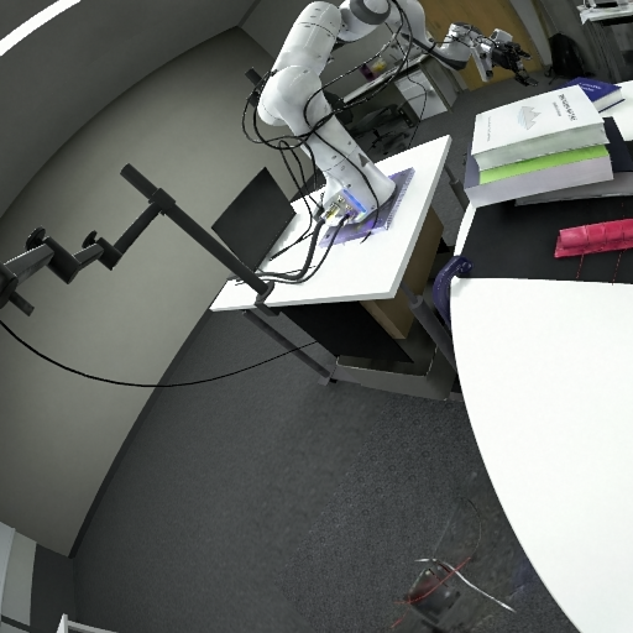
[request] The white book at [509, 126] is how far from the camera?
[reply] 0.382 m
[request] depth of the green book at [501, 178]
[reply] 0.387 m
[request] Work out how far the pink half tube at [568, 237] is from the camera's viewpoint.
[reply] 0.320 m
